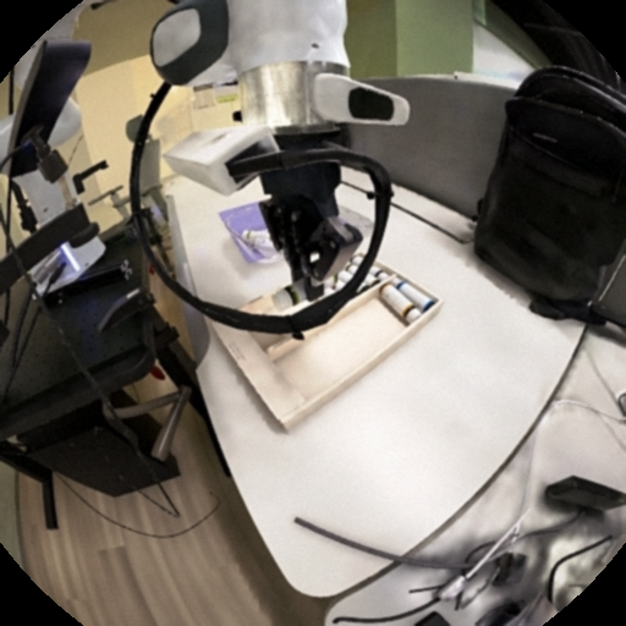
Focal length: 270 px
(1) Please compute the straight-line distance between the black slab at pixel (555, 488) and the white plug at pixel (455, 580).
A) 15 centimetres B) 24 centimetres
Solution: A
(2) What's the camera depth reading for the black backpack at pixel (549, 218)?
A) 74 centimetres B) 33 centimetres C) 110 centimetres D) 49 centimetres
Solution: B
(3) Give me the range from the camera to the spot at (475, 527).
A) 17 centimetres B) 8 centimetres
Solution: A
